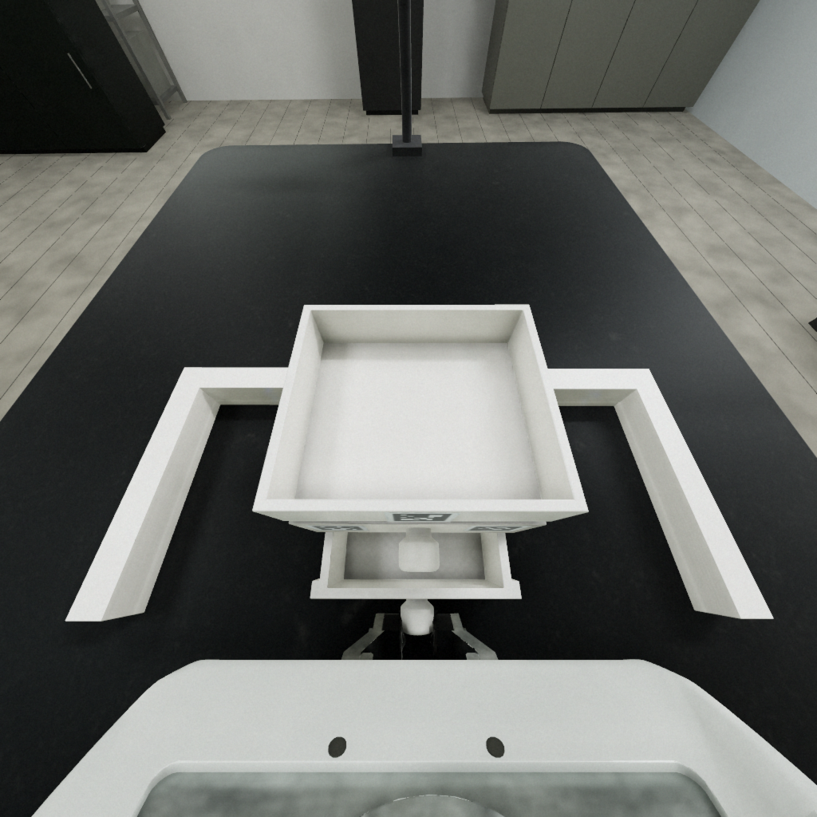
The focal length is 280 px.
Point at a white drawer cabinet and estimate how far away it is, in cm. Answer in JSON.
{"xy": [424, 404], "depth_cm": 13.9}
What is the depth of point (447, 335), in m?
0.15
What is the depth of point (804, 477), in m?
0.22
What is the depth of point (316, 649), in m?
0.17
